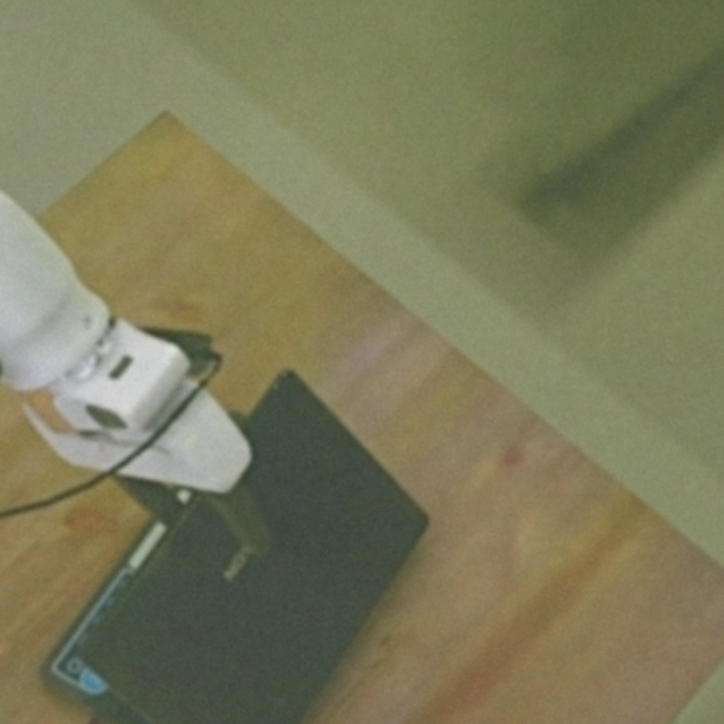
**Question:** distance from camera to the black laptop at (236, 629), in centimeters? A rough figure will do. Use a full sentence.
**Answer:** The black laptop at (236, 629) appears at a camera distance of 134 cm.

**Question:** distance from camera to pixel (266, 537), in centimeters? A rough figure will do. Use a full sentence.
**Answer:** The distance between the lens and pixel (266, 537) is 128 cm.

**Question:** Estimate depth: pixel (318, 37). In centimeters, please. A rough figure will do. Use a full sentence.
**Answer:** Pixel (318, 37) is at a depth of 265 cm.

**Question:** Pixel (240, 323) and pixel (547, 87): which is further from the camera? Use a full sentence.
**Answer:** Between pixel (240, 323) and pixel (547, 87), the one lying at greater depth is pixel (547, 87).

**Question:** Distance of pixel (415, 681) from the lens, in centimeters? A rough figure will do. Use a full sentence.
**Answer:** Measured from the camera, pixel (415, 681) is 143 cm away.

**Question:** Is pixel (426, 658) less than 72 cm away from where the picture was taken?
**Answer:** nope

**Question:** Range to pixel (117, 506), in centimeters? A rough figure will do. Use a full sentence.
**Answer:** From where the picture was taken, pixel (117, 506) is about 148 cm away.

